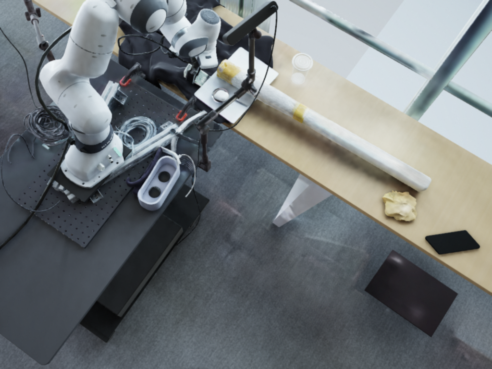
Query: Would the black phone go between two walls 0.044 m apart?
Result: nope
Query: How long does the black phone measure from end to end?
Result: 0.16 m
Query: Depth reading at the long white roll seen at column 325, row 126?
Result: 1.72 m
